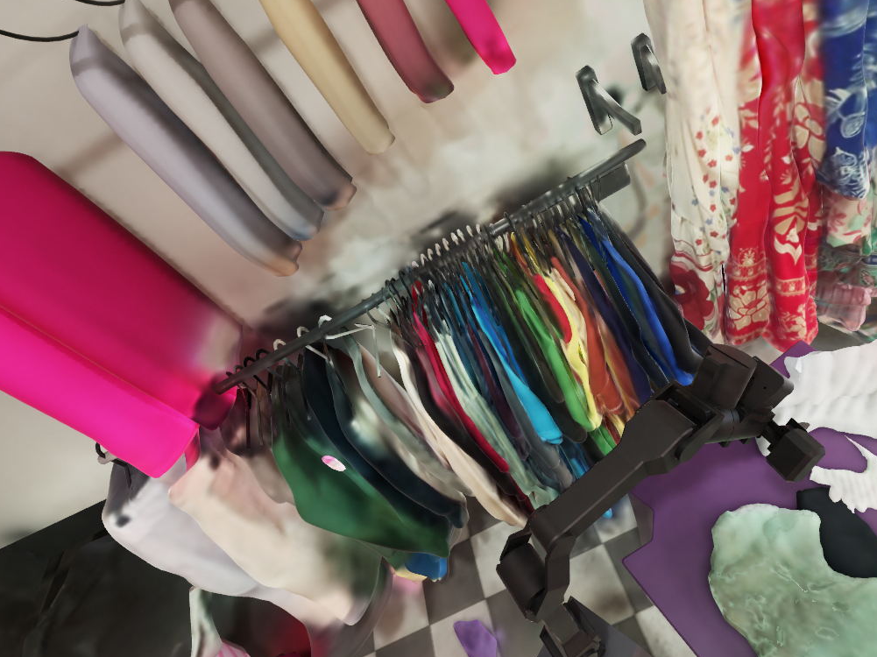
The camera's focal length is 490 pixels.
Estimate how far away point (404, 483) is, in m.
1.055
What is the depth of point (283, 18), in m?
0.723
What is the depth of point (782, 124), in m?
0.766
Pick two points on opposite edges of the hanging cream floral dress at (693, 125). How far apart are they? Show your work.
Physical size ≈ 10.3 cm
Edges: (664, 129), (719, 123)
Size in pixels = √((719 - 664)² + (129 - 123)²) = 55 px
